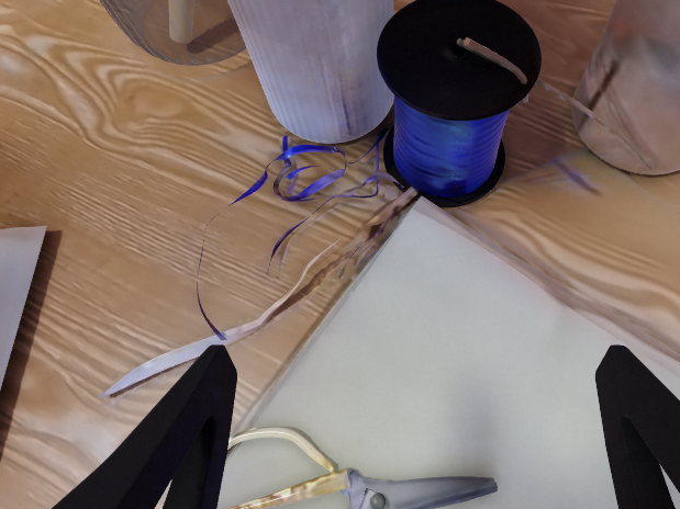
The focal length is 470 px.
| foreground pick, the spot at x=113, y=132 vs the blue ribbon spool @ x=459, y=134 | the blue ribbon spool @ x=459, y=134 |
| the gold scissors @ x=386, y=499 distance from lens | 25.6 centimeters |
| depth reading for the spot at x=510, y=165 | 32.6 centimeters |
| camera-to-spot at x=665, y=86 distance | 23.5 centimeters |
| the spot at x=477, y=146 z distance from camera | 27.0 centimeters |
